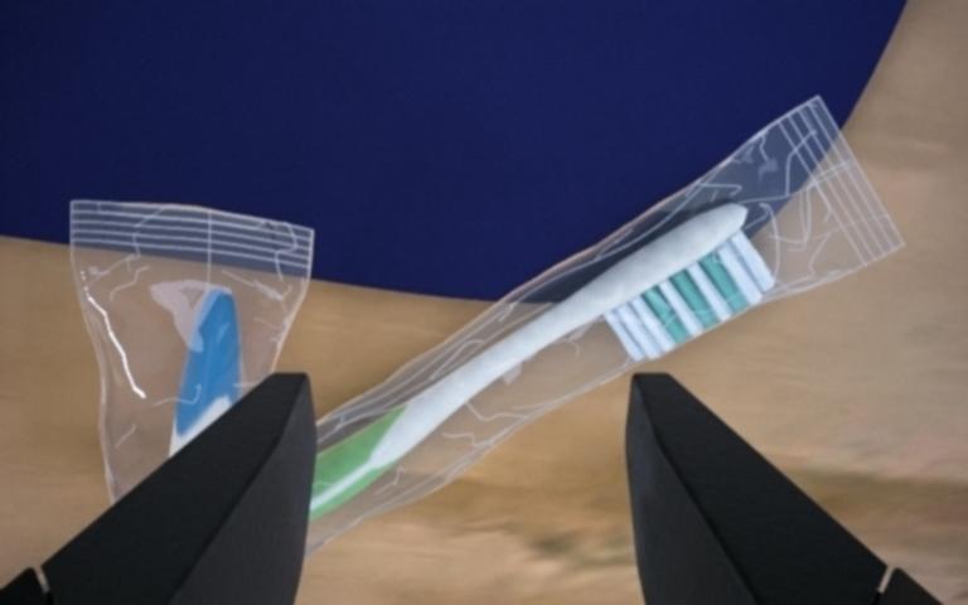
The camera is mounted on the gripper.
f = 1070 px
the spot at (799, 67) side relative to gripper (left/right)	right
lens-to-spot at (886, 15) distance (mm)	153
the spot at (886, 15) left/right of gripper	right
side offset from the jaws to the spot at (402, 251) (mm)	left by 12
